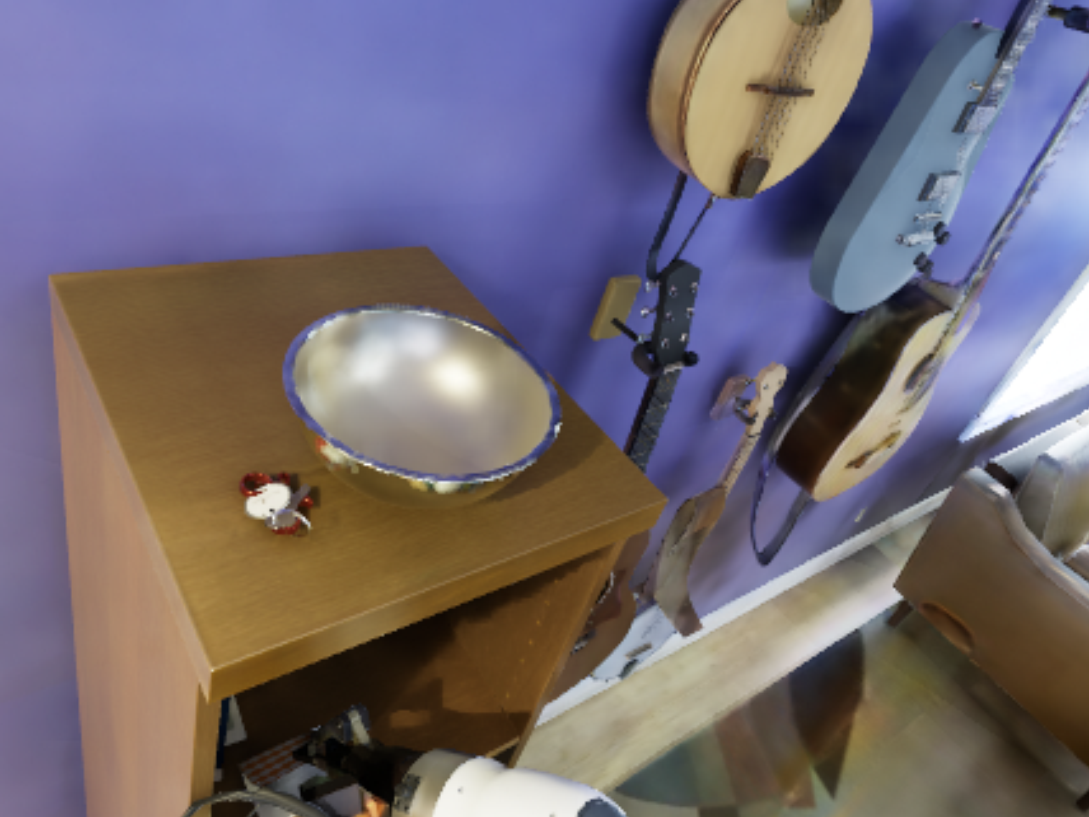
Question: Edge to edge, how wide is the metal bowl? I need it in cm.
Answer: 18.9 cm

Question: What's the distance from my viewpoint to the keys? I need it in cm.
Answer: 53.8 cm

